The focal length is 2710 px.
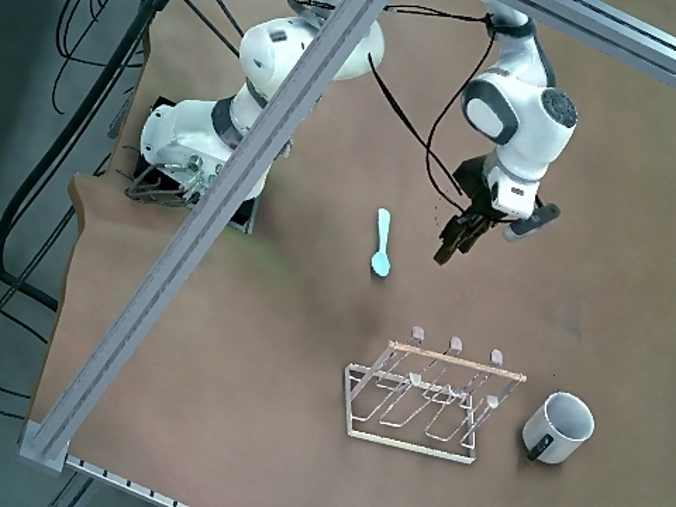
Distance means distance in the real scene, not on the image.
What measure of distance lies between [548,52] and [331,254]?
79.1cm

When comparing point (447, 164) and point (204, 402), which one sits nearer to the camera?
point (204, 402)

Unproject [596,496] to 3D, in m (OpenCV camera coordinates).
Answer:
(0.432, 0.406, 4.524)

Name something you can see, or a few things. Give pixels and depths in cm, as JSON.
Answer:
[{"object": "white cup rack", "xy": [496, 354], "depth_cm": 437.5}, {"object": "blue spoon", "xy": [383, 266], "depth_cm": 460.0}]

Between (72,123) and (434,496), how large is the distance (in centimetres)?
100.7

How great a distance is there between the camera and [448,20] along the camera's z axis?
5.05 m

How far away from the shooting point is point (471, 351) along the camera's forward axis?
15.043 feet

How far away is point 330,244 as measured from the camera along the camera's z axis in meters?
4.58

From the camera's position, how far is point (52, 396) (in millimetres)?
4130

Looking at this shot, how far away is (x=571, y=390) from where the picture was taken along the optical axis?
463.9cm

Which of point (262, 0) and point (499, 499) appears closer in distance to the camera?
point (499, 499)

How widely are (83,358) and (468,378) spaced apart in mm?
706

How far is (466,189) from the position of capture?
4.31 meters

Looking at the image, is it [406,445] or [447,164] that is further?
[447,164]

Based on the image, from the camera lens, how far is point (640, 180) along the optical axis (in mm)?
5034

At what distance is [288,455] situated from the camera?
4.27 meters

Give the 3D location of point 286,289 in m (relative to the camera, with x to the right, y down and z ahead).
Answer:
(-0.085, 0.059, 4.475)

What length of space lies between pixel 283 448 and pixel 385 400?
0.18m
